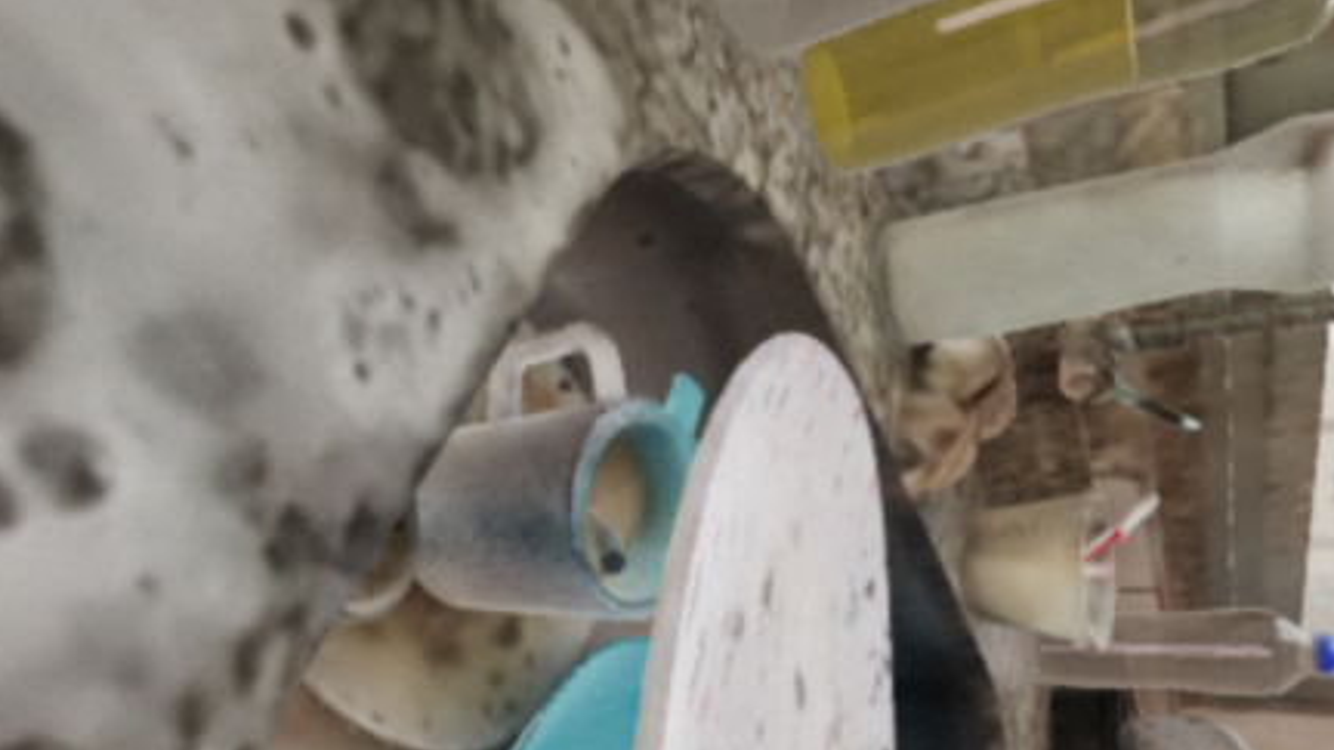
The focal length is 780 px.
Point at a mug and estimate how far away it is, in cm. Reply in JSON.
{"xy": [511, 560], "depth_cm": 27.4}
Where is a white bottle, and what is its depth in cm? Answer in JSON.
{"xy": [1323, 226], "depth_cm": 30.2}
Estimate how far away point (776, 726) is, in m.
0.14
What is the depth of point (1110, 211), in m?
0.34
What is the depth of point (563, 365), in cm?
38.1
